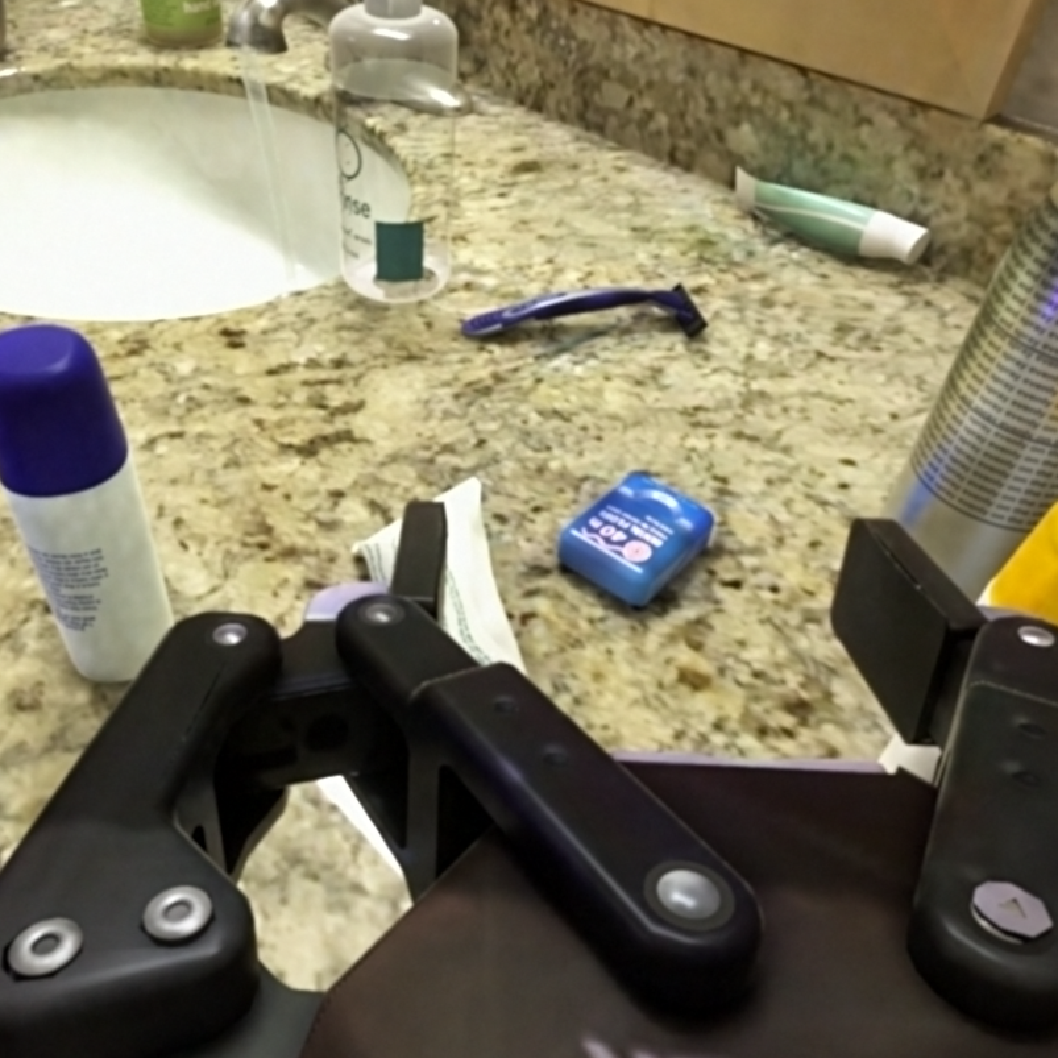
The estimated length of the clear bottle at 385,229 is 127 mm.
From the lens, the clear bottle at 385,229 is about 453 mm away.
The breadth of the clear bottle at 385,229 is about 57 mm.
